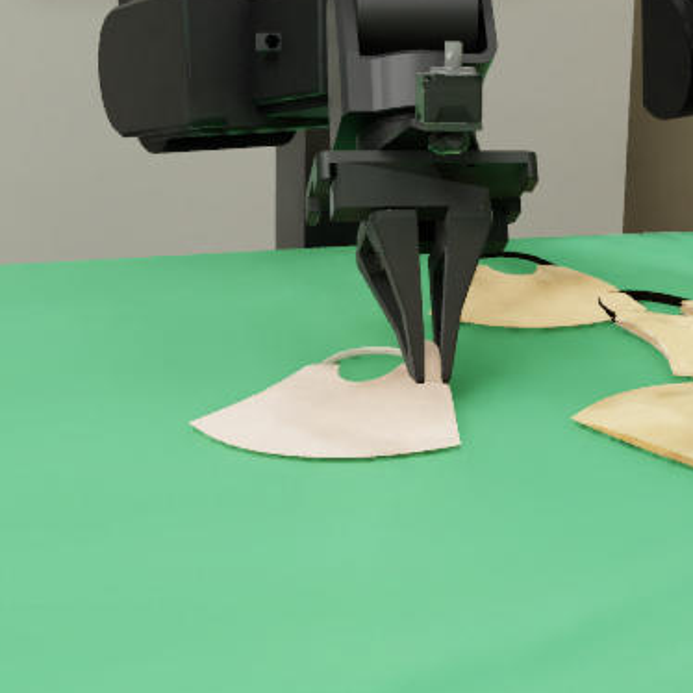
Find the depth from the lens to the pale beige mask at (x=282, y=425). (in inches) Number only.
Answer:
32.7
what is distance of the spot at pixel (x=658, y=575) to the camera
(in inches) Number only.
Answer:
27.2
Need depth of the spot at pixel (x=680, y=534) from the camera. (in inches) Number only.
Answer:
28.7
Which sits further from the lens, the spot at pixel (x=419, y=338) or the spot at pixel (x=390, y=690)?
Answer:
spot at pixel (x=419, y=338)
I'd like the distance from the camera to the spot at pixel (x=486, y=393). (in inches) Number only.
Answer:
35.1
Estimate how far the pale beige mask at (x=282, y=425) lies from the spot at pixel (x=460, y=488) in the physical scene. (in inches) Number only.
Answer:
3.7
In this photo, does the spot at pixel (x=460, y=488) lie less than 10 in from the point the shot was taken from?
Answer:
No
